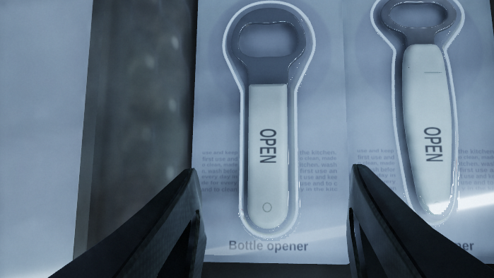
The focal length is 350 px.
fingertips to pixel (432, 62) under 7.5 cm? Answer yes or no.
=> no
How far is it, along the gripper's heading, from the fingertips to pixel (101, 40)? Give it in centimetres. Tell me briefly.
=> Roughly 4.1 cm ahead of the tips.
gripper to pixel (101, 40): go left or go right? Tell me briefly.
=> My answer: left.
